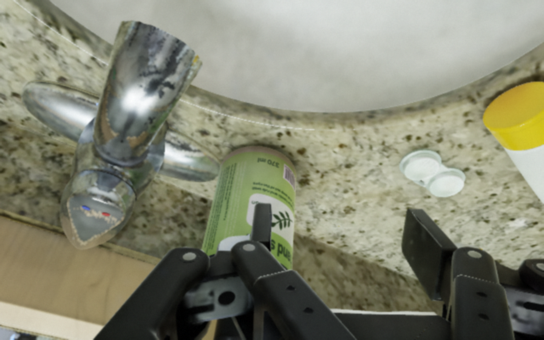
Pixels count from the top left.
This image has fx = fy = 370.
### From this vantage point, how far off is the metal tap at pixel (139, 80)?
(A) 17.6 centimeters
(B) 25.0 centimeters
(A) 17.6 centimeters

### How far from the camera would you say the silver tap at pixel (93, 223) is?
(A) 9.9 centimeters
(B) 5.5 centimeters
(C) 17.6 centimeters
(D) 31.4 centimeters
(C) 17.6 centimeters

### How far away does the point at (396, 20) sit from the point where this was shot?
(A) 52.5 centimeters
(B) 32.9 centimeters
(B) 32.9 centimeters

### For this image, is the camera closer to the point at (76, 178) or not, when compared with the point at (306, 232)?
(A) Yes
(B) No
(A) Yes

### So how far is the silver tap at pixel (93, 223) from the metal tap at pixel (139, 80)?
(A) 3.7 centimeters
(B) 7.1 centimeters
(B) 7.1 centimeters

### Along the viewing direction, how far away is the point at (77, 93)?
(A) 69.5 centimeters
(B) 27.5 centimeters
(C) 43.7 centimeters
(B) 27.5 centimeters

